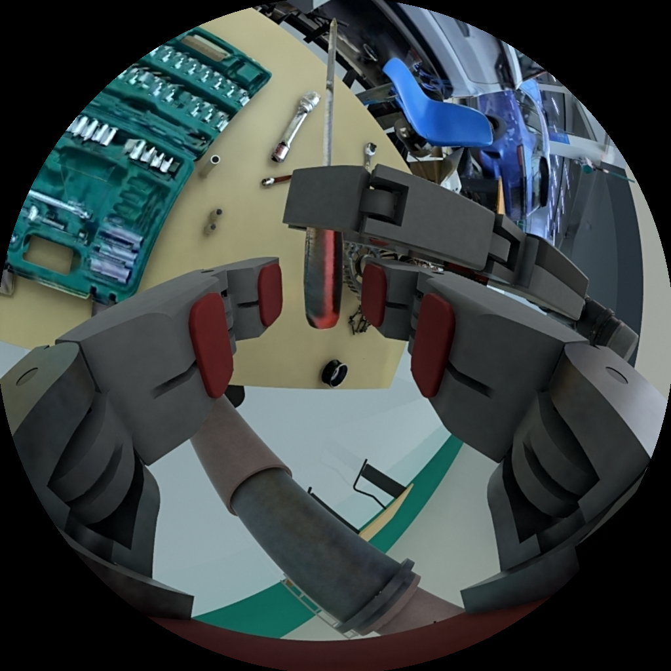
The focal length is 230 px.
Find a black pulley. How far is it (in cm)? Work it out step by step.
Pixel: (338, 372)
Endpoints: (328, 384), (340, 362)
Size in pixels = √((340 - 328)² + (384 - 362)²) = 25 px
Real size ≈ 5.4 cm
Depth = focal length × real size / size in pixels = 230 × 5.4 / 25 = 49.7 cm
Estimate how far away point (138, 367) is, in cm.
3.8
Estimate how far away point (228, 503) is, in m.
0.31
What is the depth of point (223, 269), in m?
0.08
